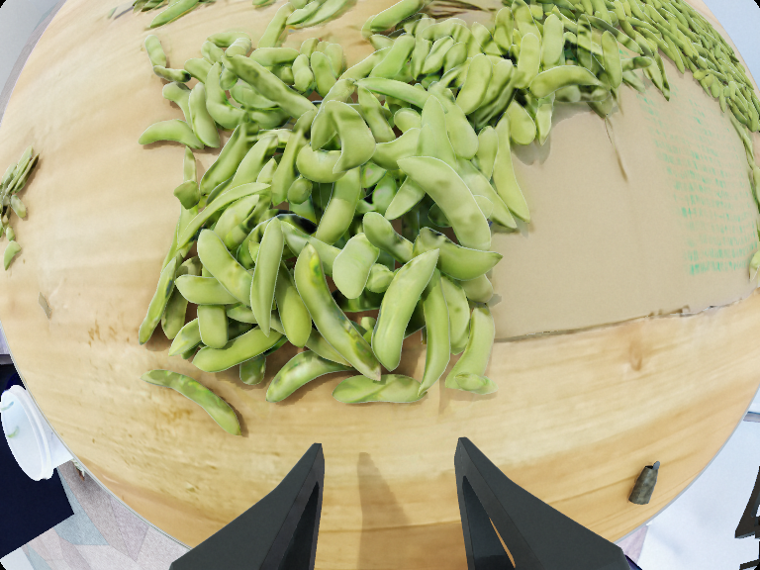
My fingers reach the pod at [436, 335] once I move 1.9 cm to the right, 3.7 cm up and 2.7 cm forward.
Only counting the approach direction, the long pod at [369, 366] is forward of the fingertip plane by 3.1 cm.
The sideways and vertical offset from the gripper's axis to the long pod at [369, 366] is 0.8 cm to the left and 2.0 cm up.
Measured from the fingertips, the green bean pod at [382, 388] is 3.6 cm away.
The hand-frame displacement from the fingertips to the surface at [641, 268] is 15.8 cm to the right, 5.5 cm up and 6.5 cm forward.
